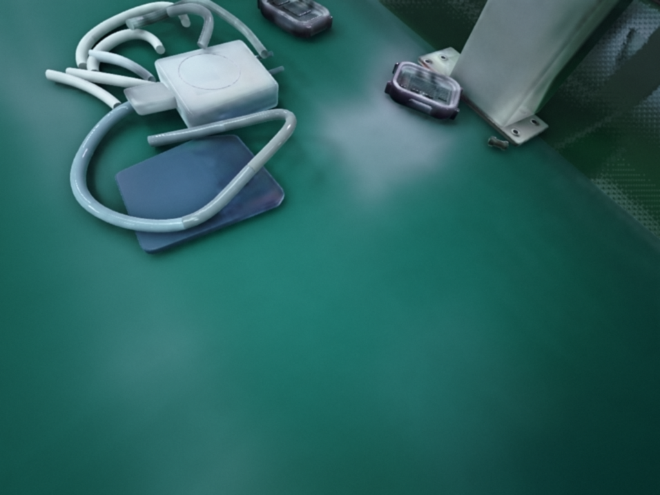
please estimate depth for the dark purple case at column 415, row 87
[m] around 0.204 meters
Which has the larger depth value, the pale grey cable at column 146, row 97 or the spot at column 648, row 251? the spot at column 648, row 251
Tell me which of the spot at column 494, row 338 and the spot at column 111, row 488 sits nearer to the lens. the spot at column 111, row 488
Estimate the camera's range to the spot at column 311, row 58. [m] around 0.219 meters
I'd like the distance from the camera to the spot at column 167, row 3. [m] around 0.203 meters
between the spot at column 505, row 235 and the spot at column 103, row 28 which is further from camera the spot at column 103, row 28
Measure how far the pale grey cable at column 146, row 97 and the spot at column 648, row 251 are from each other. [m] around 0.284 meters
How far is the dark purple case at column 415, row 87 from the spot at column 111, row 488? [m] around 0.242 meters
